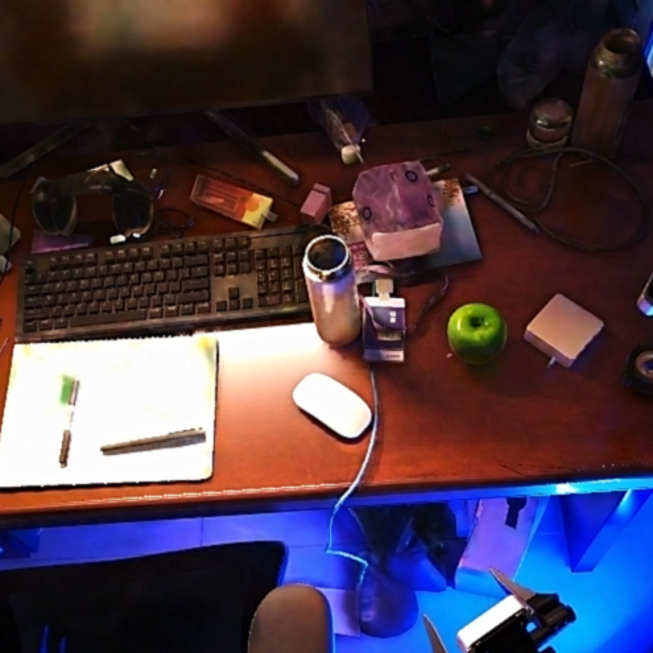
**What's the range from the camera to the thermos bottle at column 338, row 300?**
1.16 m

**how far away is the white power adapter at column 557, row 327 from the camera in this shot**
1.22 m

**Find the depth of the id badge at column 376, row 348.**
1.26 m

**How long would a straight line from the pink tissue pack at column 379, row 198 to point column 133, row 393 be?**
0.45 m

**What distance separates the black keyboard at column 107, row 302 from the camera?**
1.31 m

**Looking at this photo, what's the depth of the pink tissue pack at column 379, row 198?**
1.29 m

